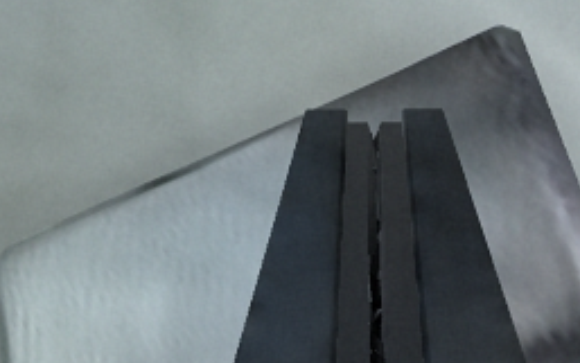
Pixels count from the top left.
Question: Between the point at 420,129 and the point at 186,181, which is nearer the lens?
Answer: The point at 420,129

Question: Would you say the point at 143,296 sits under 8 cm away from the camera? True or false?
Answer: False

Question: So how far away from us is the point at 513,62 in this picture? A rough figure will do.
Answer: 19 cm

Question: Please determine how far apart the point at 143,296 and the point at 513,62 are. A rough figure will do.
Answer: 10 cm

Question: need distance the point at 177,298 to the point at 572,332
A rough figure will do.
Answer: 8 cm

